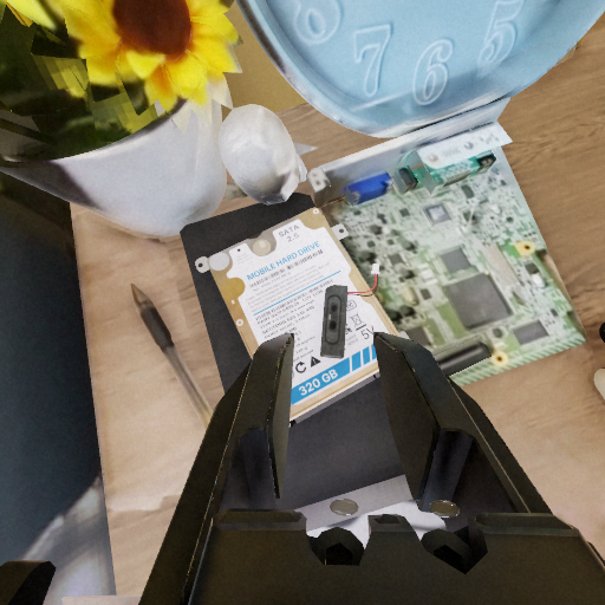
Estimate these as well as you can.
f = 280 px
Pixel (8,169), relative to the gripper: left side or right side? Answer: Looks like left.
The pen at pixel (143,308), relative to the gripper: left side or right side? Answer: Looks like left.
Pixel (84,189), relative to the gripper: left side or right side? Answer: Looks like left.
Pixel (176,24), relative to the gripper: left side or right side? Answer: Looks like left.
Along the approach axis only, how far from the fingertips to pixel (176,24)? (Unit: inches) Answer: Something like 1.8 inches.
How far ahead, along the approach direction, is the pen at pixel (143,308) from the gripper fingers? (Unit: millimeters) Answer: 62 millimeters in the pointing direction.
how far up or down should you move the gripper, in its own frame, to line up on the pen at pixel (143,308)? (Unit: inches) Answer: You'd move 0.9 inches down.
